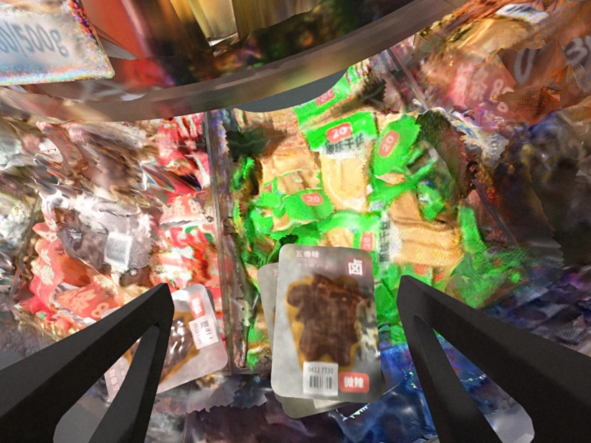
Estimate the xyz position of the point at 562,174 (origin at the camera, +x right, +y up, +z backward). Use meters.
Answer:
(0.184, 0.032, -0.231)

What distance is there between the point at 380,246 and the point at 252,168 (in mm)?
144

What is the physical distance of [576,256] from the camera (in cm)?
24.0

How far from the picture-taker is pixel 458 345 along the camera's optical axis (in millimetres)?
83

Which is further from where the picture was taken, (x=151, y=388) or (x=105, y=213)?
(x=105, y=213)

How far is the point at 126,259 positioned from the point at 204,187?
0.320 feet

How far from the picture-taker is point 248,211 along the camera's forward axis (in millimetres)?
298

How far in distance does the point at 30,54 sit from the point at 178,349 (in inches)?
8.80

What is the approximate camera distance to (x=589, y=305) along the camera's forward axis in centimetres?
49.3

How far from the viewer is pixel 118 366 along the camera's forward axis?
260 mm

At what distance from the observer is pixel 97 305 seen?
29.7 centimetres

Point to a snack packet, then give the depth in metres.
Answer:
(320, 358), 0.216 metres

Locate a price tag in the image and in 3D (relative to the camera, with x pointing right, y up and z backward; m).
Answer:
(72, 45), at (-0.104, 0.082, -0.138)

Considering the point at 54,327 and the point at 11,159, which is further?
the point at 54,327

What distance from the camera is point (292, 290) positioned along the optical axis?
23.6cm

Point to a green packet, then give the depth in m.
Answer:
(318,208), 0.297 m

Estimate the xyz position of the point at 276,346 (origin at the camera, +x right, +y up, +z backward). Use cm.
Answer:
(-1.4, -8.9, -21.8)

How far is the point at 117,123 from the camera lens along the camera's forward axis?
0.25 m

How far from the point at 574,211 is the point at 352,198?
0.513 ft

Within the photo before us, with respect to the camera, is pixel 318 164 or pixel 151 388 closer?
pixel 151 388
